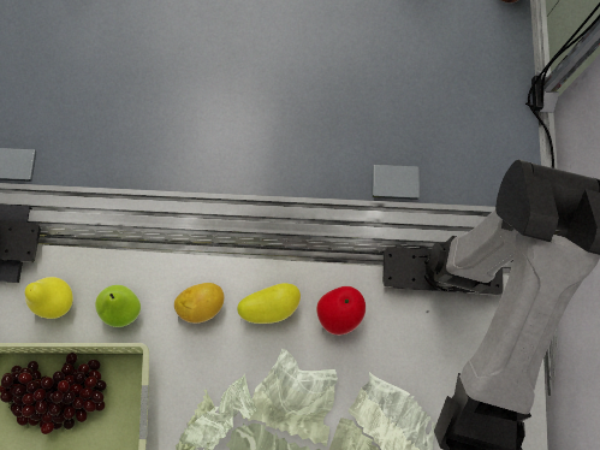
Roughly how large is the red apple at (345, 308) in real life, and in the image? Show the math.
True size ≈ 8.0 cm
Edge pixels: (319, 321), (364, 299)
Apparent size = √((364 - 319)² + (321 - 299)²) = 50 px
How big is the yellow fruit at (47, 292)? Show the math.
True size ≈ 6.7 cm
Edge pixels: (43, 279), (55, 317)
Apparent size = √((55 - 43)² + (317 - 279)²) = 40 px
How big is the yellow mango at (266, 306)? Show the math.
True size ≈ 10.6 cm
Edge pixels: (239, 315), (300, 295)
Apparent size = √((300 - 239)² + (315 - 295)²) = 64 px
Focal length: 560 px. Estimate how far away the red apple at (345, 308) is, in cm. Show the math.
Distance from the camera = focal length · true size / apparent size = 560 · 8.0 / 50 = 89.6 cm
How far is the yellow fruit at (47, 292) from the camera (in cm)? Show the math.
Distance from the camera = focal length · true size / apparent size = 560 · 6.7 / 40 = 93.8 cm
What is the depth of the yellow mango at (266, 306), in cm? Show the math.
Distance from the camera = focal length · true size / apparent size = 560 · 10.6 / 64 = 92.8 cm
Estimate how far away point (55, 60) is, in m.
1.128
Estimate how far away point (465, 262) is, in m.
0.769
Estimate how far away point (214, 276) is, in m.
0.992
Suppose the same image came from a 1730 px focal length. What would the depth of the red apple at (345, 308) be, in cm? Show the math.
Distance from the camera = focal length · true size / apparent size = 1730 · 8.0 / 50 = 276.8 cm
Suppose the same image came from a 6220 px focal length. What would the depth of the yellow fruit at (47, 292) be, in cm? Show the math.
Distance from the camera = focal length · true size / apparent size = 6220 · 6.7 / 40 = 1041.8 cm
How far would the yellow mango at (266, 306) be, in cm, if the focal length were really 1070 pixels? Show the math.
Distance from the camera = focal length · true size / apparent size = 1070 · 10.6 / 64 = 177.2 cm
